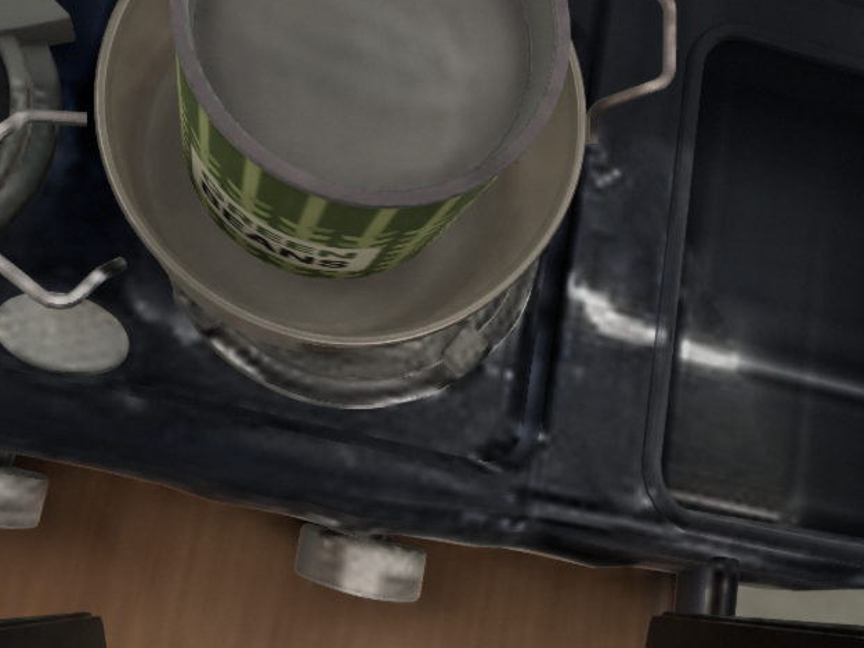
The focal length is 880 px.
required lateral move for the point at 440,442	right
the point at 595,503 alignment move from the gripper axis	right by 5.1 cm, down by 3.4 cm
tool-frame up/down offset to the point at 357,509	down by 3.0 cm
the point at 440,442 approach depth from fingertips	7.9 cm
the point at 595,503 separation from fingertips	9.5 cm
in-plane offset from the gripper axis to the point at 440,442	right by 1.7 cm, down by 2.2 cm
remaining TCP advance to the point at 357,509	6.7 cm
